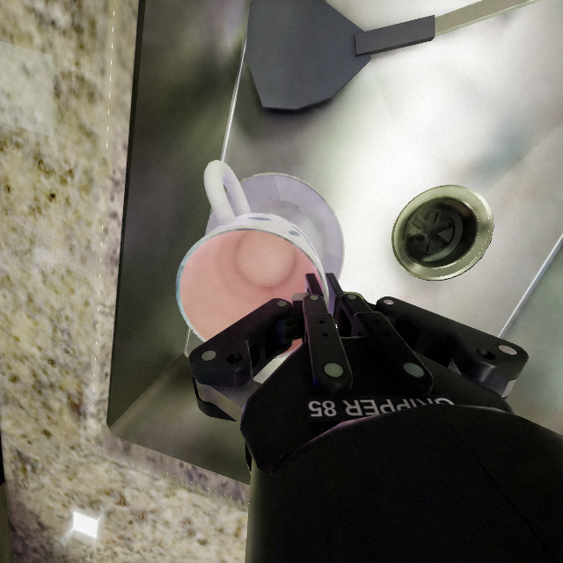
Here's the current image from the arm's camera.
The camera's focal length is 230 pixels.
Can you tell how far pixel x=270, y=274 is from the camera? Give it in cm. ~23.2 cm
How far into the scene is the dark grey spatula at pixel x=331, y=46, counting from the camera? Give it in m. ~0.223 m
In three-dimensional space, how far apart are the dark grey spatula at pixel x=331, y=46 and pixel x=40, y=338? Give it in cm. ~35.6 cm
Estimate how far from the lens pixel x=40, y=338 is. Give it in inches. ~7.0 in
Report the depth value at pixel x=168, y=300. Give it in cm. ~25.4 cm
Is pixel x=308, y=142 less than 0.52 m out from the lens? Yes
